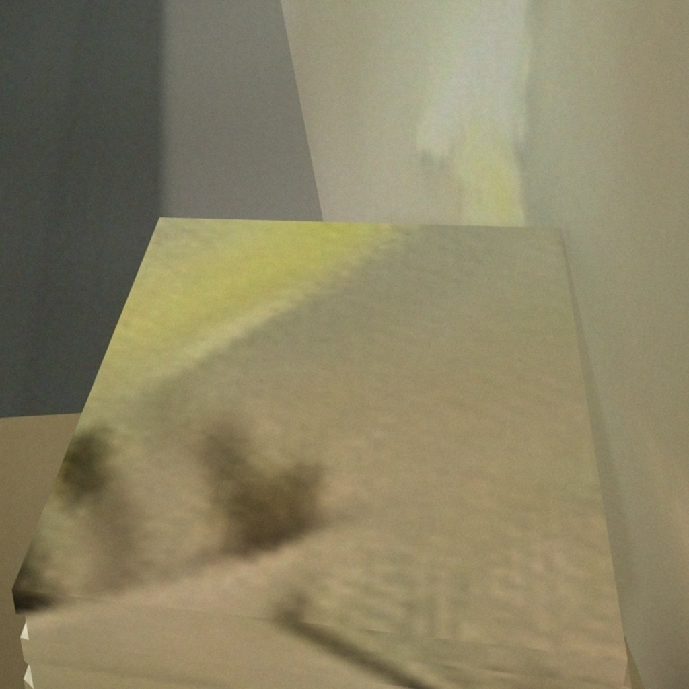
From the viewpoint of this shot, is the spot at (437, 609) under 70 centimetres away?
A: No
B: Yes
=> B
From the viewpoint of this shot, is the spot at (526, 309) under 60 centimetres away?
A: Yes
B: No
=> A
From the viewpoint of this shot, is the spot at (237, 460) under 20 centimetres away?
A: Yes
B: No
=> B
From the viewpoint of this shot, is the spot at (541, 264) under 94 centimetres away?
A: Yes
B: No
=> A
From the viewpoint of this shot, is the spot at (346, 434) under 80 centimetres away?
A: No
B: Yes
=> B
